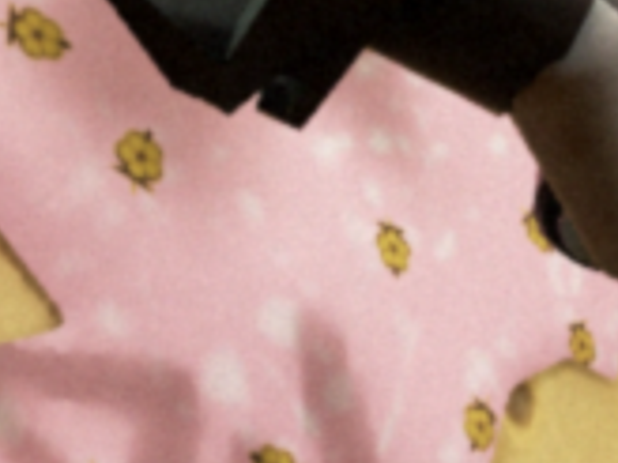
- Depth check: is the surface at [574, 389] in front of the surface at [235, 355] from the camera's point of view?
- nope
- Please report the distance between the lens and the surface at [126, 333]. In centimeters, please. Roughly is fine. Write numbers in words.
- forty-three centimetres
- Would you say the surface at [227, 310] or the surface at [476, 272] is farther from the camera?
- the surface at [476, 272]
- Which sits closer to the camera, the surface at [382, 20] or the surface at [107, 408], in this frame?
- the surface at [382, 20]
